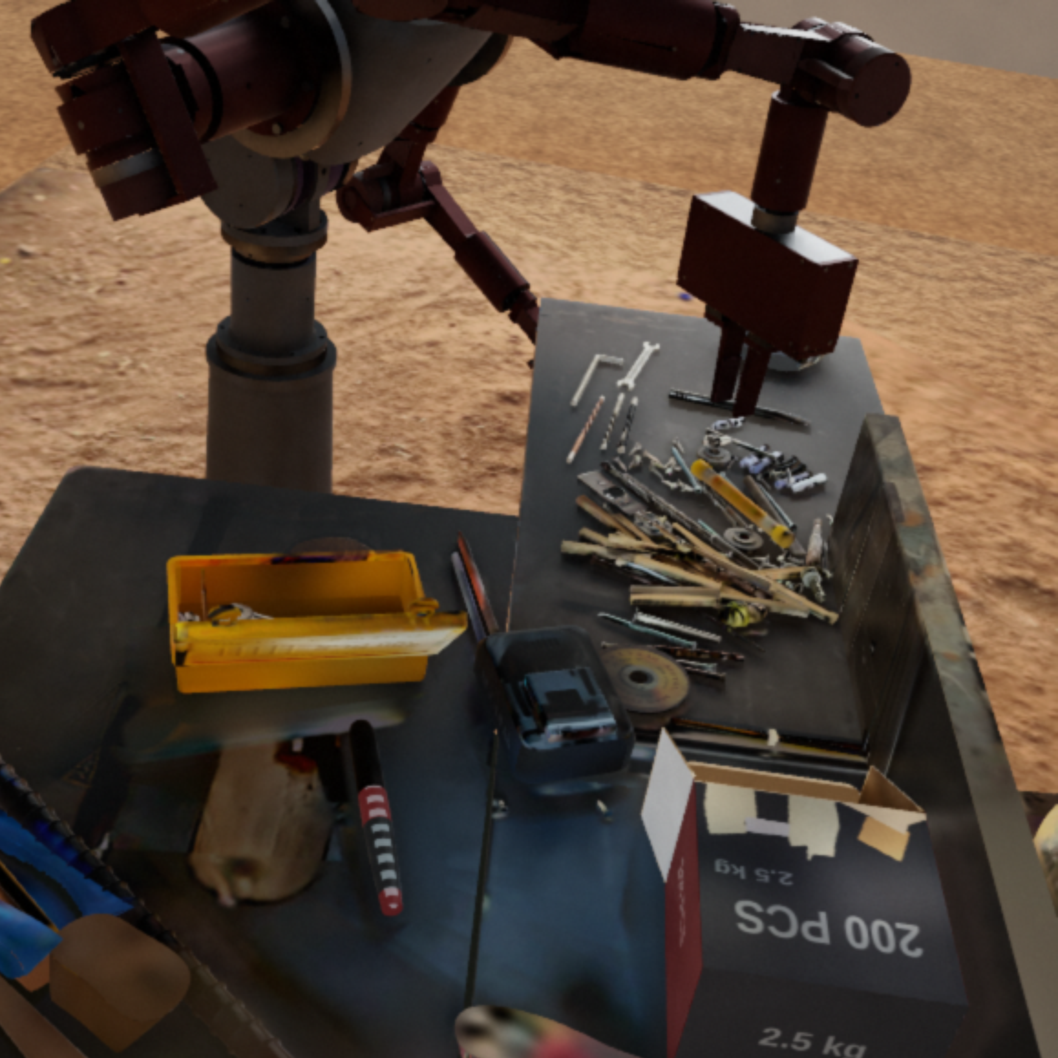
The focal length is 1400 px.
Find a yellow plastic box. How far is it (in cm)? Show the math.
Location: (353, 644)
Edges: (170, 625), (463, 611)
Size in the image = √((463 - 170)² + (625 - 611)²) = 293 px
Physical size ≈ 17.3 cm
Distance = focal length · physical size / size in the image = 1400 · 17.3 / 293 = 82.7 cm
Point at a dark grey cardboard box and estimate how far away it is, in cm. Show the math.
Location: (828, 885)
Edges: (665, 904), (955, 947)
Size in the image = √((955 - 665)² + (947 - 904)²) = 293 px
Physical size ≈ 16.2 cm
Distance = focal length · physical size / size in the image = 1400 · 16.2 / 293 = 77.4 cm
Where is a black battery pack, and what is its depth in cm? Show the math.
Location: (541, 678)
Edges: (495, 725), (612, 680)
Size in the image = √((612 - 495)² + (725 - 680)²) = 125 px
Physical size ≈ 8.4 cm
Distance = focal length · physical size / size in the image = 1400 · 8.4 / 125 = 94.1 cm
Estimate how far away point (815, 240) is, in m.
1.15
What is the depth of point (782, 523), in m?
1.17
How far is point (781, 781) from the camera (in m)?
0.91
